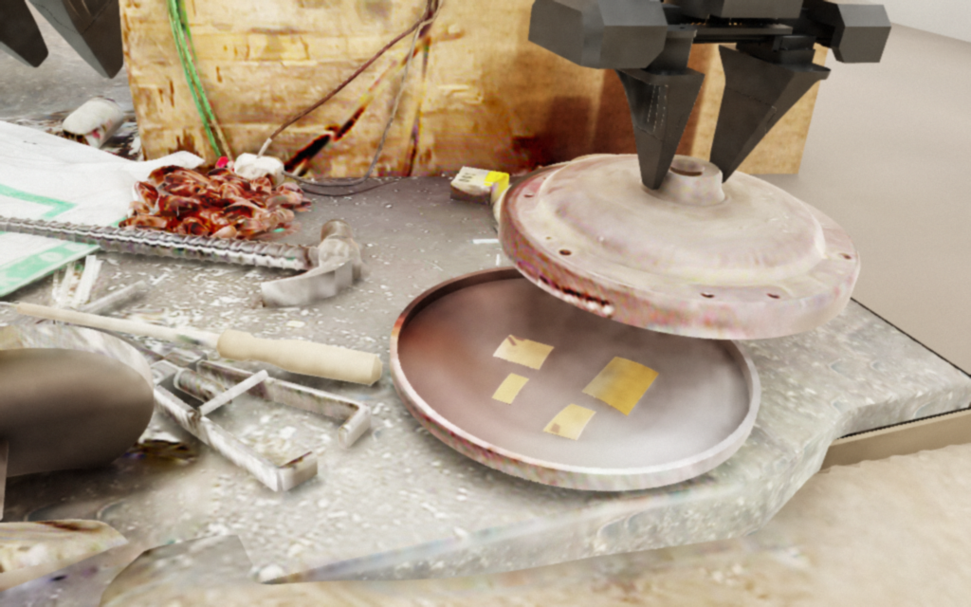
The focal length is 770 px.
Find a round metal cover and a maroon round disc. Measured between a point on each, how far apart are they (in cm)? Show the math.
Round metal cover: pixel (671, 281), depth: about 37.0 cm
Maroon round disc: pixel (461, 338), depth: about 45.1 cm
Offset across the image: about 10.8 cm
Depth offset = 45.1 - 37.0 = 8.1 cm
Total distance = sqrt(offset across the image^2 + depth offset^2) = sqrt(10.8^2 + 8.1^2) = 13.5 cm
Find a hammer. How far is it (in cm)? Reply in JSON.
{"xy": [340, 258], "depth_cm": 50.9}
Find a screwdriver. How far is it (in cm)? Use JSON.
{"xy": [365, 372], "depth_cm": 41.2}
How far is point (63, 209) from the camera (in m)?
0.56
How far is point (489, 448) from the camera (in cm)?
34.8
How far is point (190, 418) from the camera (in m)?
0.37
